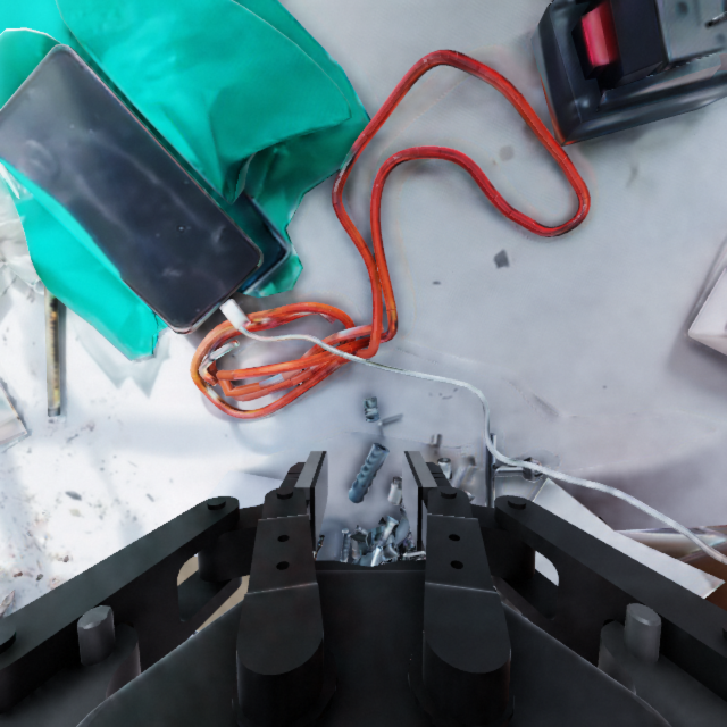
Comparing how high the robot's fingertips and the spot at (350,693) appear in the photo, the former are higher.
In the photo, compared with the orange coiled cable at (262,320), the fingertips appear lower.
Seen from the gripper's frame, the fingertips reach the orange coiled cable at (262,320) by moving 64 mm to the left, 66 mm up and 86 mm forward.
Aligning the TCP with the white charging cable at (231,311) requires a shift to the left.
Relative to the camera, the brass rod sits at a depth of 235 mm.
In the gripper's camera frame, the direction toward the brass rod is up.
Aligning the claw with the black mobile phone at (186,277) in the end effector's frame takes 108 mm to the left and 92 mm up.
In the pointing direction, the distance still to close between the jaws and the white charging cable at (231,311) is 82 mm.
